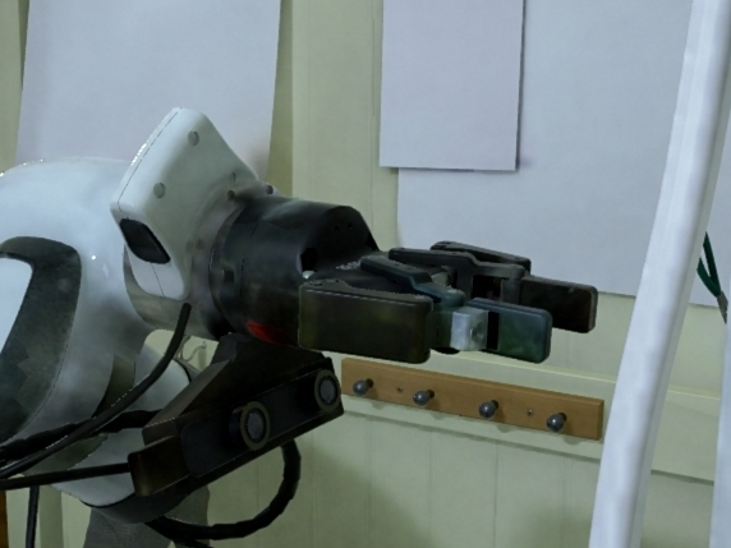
(1) Tell me the distance from the viewpoint to the paper sheet @ [459, 104]. Answer in inches.
Solution: That's 45.4 inches.
(2) Tell me by how much pixel [137, 100] is farther from the camera than pixel [37, 348]. Answer in inches.
Solution: That's about 31.3 inches.
(3) How far do you reckon pixel [617, 229] is from the paper sheet @ [459, 104] (inches)?
Solution: I'd say 8.7 inches.
(4) Please tell me whether pixel [555, 530] or pixel [64, 445] is farther from the camera.
Solution: Pixel [555, 530].
(5) Camera distance of pixel [617, 229] (inches)?
Solution: Its depth is about 43.3 inches.
(6) Tell me the distance from the camera to pixel [430, 376]. Answer in inches.
Solution: The depth is 47.8 inches.
(7) What's the camera depth reading for pixel [336, 355] (inches)?
Solution: It's about 50.7 inches away.
